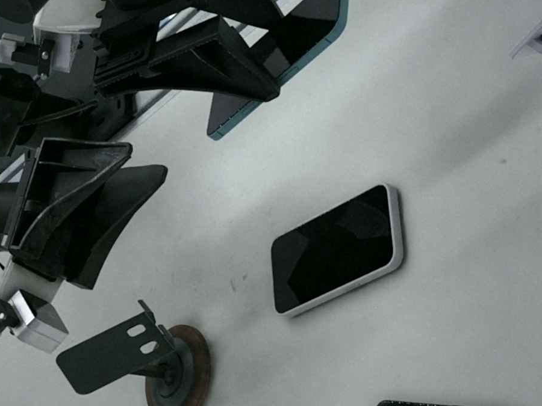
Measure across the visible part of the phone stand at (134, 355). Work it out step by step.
True span ≈ 11.8 cm
Edges: (88, 338), (209, 383)
Span in pixels = √((209 - 88)² + (383 - 338)²) = 129 px
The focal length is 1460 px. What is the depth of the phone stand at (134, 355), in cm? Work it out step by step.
Distance = focal length × true span / span in pixels = 1460 × 11.8 / 129 = 133.6 cm
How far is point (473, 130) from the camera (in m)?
1.114
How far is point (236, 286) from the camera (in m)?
1.315
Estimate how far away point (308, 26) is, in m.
1.012
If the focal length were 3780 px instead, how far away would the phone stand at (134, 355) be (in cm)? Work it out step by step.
Distance = focal length × true span / span in pixels = 3780 × 11.8 / 129 = 345.8 cm
